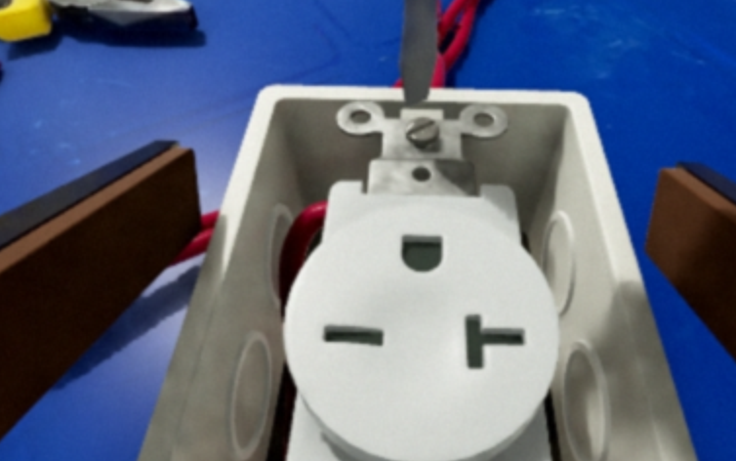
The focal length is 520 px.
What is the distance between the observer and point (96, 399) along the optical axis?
121 millimetres

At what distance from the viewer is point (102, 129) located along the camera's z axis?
0.555ft

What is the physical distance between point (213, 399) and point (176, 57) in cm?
14.7

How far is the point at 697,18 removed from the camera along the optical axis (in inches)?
7.51

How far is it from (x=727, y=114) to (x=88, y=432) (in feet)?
0.64

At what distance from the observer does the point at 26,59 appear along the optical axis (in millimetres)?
193

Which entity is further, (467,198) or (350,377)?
(467,198)

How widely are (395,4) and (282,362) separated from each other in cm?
15.1

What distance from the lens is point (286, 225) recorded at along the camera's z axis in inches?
4.62

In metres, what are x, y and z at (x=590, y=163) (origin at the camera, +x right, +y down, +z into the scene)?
(0.041, -0.013, 0.093)

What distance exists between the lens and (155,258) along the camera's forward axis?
0.253ft

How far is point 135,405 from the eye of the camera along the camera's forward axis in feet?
0.39

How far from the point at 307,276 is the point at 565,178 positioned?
61 mm

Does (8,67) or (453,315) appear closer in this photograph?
(453,315)

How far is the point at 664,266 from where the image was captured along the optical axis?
7.7 centimetres

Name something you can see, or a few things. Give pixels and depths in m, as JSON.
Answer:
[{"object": "white socket", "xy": [428, 292], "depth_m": 0.069}]

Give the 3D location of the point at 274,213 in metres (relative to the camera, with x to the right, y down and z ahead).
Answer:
(-0.018, -0.004, 0.106)

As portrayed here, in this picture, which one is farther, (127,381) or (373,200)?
(127,381)
